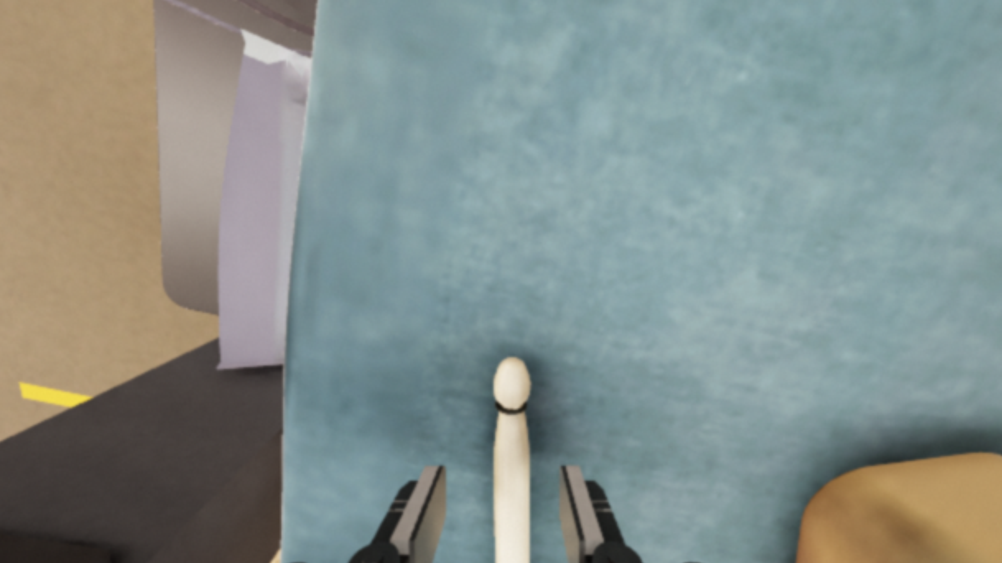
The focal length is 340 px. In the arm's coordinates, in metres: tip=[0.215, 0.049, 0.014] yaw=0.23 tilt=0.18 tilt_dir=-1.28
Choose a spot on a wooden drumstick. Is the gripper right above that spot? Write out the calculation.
Wooden drumstick: at (512, 468)
Where the gripper would land: (503, 474)
Error right in the picture ~ 0.004 m
Error up in the picture ~ 0.003 m
Picture right, in the arm's axes = (cos(yaw), sin(yaw)) = (cos(0.23), sin(0.23)) = (0.974, 0.228)
Picture up, in the arm's axes = (-sin(yaw), cos(yaw)) = (-0.228, 0.974)
Move = error right * picture right + error up * picture up = 0.004 * (0.974, 0.228) + 0.003 * (-0.228, 0.974) = (0.003, 0.004) m
Goal = tip + move = (0.215, 0.049) + (0.003, 0.004) = (0.218, 0.053) m
Distance to move = sqrt(0.003**2 + 0.004**2) = 0.005 m
Lined up (within 0.02 m)? 0.005 < 0.02, so yes
